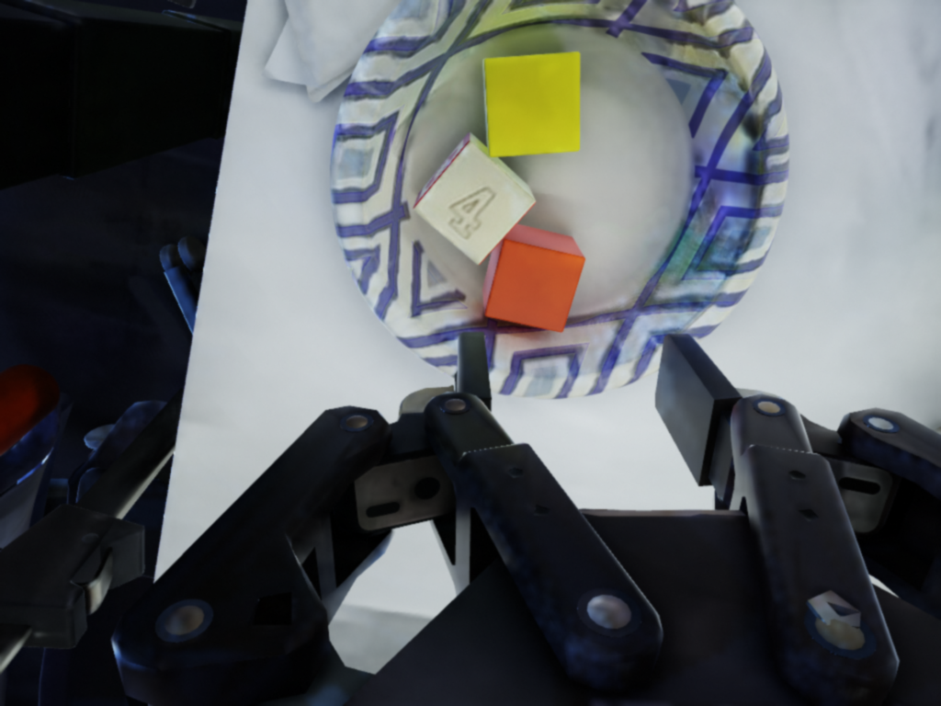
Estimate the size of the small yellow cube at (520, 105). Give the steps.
Physical span ≈ 3.0 cm
Edges: (484, 107), (579, 102)
Span in the image = √((579 - 484)² + (107 - 102)²) = 95 px
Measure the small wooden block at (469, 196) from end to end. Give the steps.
Physical span ≈ 3.4 cm
Edges: (438, 168), (509, 231)
Span in the image = √((509 - 438)² + (231 - 168)²) = 95 px
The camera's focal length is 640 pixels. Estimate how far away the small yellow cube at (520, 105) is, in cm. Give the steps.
Distance from the camera = focal length × physical span / span in the image = 640 × 3.0 / 95 = 20.2 cm
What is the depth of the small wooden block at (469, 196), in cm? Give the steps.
Distance from the camera = focal length × physical span / span in the image = 640 × 3.4 / 95 = 22.9 cm
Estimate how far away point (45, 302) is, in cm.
105.7
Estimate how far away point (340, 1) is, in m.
0.21
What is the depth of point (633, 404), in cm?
28.6
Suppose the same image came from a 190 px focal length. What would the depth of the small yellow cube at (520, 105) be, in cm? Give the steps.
Distance from the camera = focal length × physical span / span in the image = 190 × 3.0 / 95 = 6.0 cm
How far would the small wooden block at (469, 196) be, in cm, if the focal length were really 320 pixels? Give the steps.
Distance from the camera = focal length × physical span / span in the image = 320 × 3.4 / 95 = 11.5 cm
